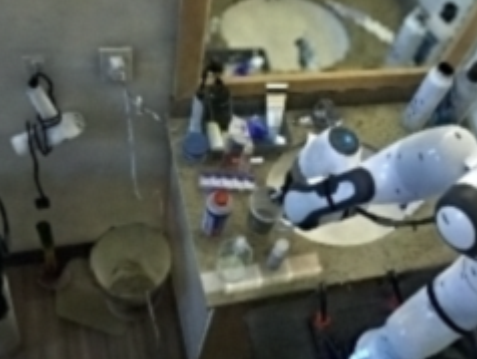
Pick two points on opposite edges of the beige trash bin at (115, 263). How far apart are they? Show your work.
Real size ≈ 25.5 cm
Opposite edges: (92, 271), (170, 271)
Size in pixels = 170 - 92 = 78 px
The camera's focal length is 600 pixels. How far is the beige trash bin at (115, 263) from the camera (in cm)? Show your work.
Depth = focal length × real size / size in pixels = 600 × 25.5 / 78 = 196.2 cm
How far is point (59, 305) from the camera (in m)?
2.164
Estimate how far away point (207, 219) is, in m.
1.449
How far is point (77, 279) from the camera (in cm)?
222.1
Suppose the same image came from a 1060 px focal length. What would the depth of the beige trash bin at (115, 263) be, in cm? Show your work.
Depth = focal length × real size / size in pixels = 1060 × 25.5 / 78 = 346.5 cm
